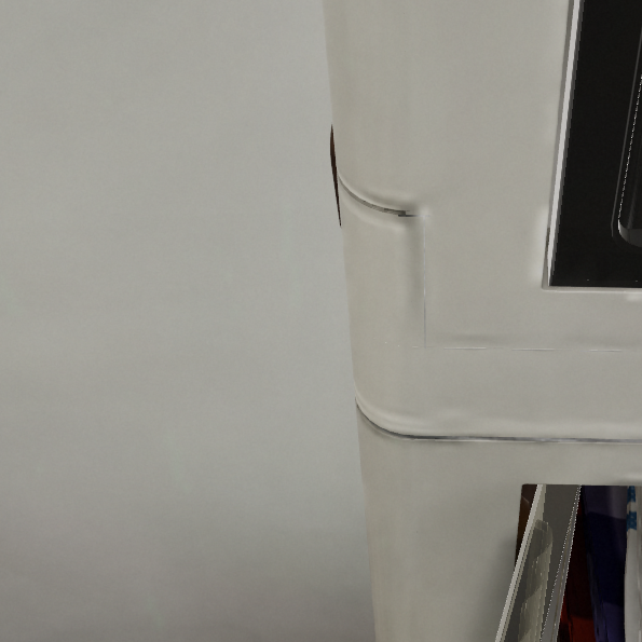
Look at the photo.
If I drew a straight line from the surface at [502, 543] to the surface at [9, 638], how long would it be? 855 millimeters
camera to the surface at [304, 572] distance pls 926 millimeters
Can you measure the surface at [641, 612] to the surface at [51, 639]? 725 millimeters
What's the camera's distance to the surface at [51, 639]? 1041 millimeters
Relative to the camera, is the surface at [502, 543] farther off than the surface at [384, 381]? yes
